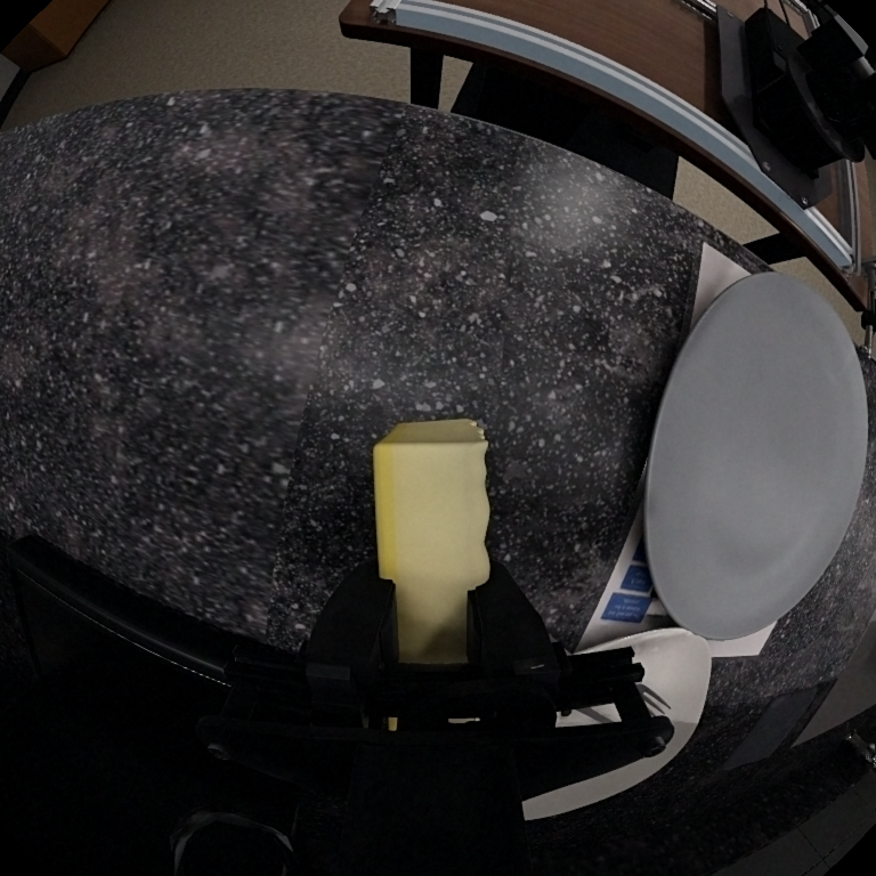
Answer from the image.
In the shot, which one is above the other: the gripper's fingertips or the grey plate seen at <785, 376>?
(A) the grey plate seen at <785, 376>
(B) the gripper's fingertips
(A)
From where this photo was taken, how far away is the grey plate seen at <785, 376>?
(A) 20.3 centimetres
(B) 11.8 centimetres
(A)
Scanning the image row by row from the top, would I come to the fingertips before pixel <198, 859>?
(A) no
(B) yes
(B)
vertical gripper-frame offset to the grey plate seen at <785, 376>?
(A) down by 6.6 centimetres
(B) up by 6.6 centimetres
(B)
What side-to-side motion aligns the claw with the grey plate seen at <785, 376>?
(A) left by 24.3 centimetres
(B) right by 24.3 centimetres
(B)
